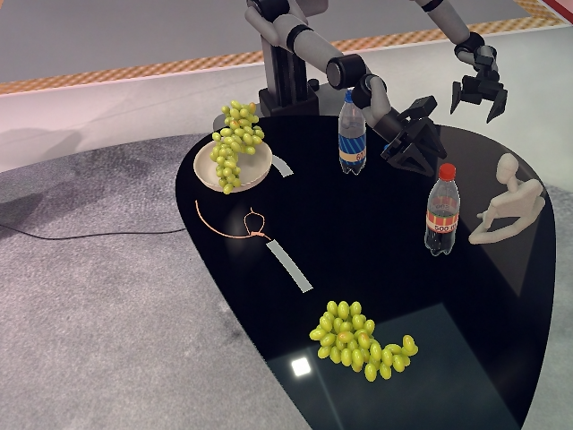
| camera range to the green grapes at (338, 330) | 4.1 ft |
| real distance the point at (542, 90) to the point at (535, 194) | 4.1 ft |
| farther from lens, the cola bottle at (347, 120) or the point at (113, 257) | The point at (113, 257) |
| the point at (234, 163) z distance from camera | 5.1 ft |
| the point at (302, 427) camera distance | 5.3 ft |
